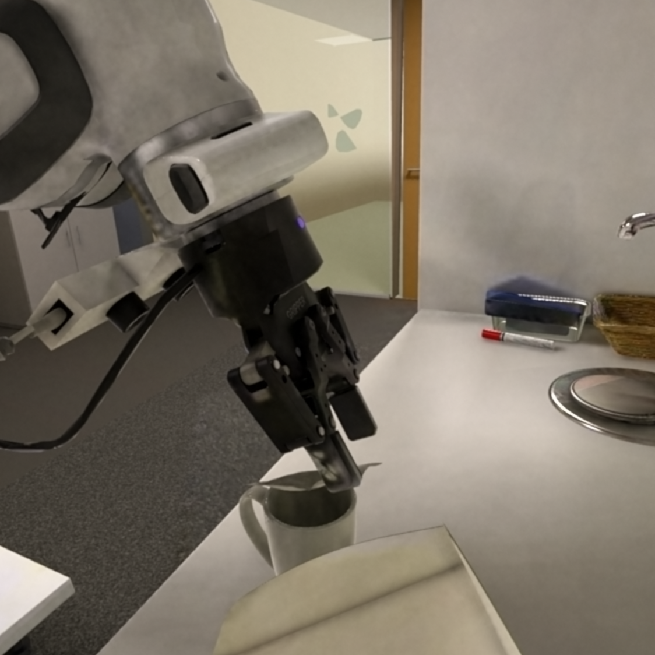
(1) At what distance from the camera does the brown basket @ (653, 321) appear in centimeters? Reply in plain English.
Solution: Around 96.6 cm.
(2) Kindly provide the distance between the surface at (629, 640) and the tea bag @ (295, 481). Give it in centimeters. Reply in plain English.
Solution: Close to 28.1 cm.
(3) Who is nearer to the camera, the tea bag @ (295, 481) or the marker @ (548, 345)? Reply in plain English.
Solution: The tea bag is the nearer one.
